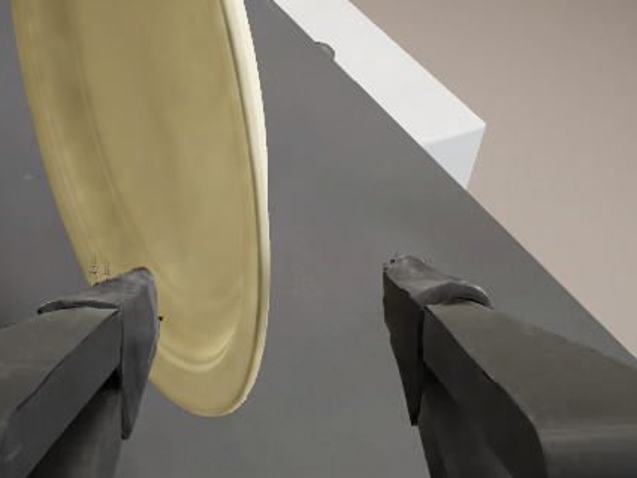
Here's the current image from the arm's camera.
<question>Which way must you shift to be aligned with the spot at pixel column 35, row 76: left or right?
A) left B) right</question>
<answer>A</answer>
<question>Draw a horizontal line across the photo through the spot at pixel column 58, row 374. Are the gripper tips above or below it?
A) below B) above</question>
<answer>B</answer>
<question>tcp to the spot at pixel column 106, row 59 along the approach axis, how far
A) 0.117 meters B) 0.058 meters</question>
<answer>A</answer>
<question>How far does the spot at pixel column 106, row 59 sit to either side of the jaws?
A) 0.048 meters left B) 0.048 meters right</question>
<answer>A</answer>
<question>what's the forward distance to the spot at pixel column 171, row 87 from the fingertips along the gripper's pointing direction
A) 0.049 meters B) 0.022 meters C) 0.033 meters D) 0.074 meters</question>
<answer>D</answer>
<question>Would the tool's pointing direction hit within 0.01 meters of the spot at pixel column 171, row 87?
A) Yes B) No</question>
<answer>B</answer>
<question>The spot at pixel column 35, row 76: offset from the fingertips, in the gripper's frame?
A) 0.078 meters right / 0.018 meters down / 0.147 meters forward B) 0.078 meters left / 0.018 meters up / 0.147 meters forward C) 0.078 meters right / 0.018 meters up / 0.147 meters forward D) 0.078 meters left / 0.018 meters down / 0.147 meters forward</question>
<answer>D</answer>
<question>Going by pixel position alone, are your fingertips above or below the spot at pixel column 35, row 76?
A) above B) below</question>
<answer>B</answer>
